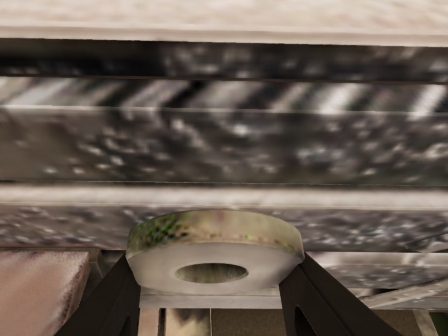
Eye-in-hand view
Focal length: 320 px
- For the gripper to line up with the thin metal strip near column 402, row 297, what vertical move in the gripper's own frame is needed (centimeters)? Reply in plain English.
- 12.3 cm down relative to the gripper axis.
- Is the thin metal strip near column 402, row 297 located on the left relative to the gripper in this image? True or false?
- false
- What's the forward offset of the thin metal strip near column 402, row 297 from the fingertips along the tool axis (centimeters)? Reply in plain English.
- 8.1 cm ahead.
